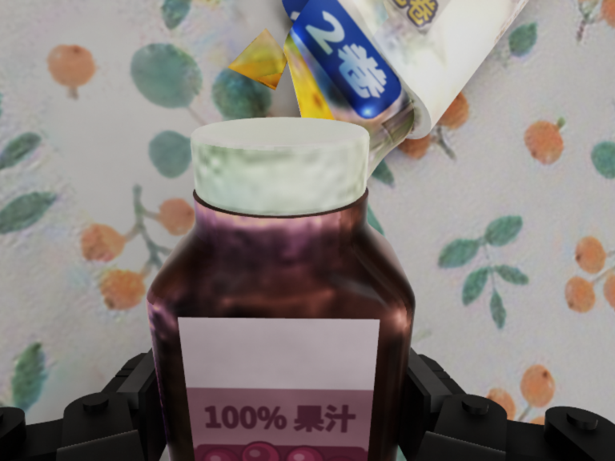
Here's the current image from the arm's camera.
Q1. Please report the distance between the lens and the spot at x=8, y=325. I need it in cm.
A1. 19.2 cm.

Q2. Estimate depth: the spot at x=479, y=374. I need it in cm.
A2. 23.9 cm.

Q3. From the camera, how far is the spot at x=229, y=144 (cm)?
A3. 8.2 cm.

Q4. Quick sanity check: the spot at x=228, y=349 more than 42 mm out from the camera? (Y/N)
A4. Y.

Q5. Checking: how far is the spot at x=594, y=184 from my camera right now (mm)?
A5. 262 mm.

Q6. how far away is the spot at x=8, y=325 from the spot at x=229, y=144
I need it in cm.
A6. 17.4 cm.

